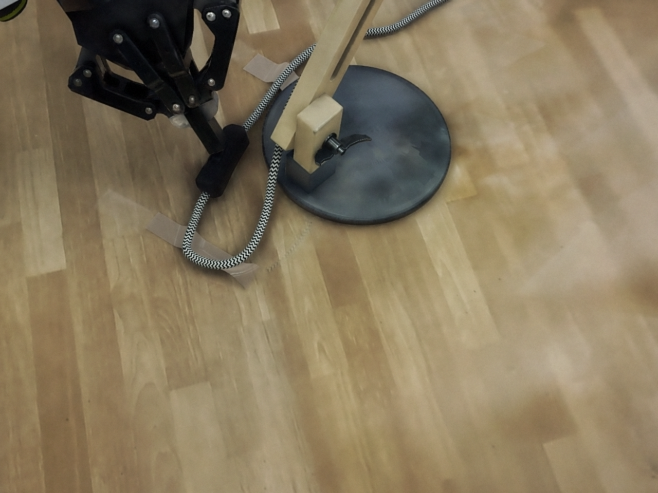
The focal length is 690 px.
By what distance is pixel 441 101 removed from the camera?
57.5 centimetres

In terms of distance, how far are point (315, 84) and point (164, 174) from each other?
14.8 centimetres

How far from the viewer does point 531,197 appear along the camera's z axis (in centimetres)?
53.7

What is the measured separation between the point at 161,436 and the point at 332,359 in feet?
0.395

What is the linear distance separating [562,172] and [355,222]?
175mm

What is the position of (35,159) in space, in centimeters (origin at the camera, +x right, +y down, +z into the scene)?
(-22.1, -6.5, 52.2)

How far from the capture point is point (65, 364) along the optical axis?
45.2 centimetres

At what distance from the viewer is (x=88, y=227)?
499 mm

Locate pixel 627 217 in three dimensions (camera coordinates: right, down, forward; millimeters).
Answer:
(231, -22, 535)

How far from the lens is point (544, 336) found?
1.590 ft

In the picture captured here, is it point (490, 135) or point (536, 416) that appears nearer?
point (536, 416)

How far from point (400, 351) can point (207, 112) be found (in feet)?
0.692

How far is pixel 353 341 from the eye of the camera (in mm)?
473

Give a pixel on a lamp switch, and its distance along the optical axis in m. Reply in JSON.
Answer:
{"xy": [215, 166], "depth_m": 0.507}

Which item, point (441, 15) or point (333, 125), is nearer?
point (333, 125)

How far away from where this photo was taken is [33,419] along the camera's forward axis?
0.435 meters

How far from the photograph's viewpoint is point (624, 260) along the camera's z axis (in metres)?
0.517

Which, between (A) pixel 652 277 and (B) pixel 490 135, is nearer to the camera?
(A) pixel 652 277

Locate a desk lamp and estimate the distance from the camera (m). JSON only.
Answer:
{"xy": [337, 128], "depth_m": 0.469}
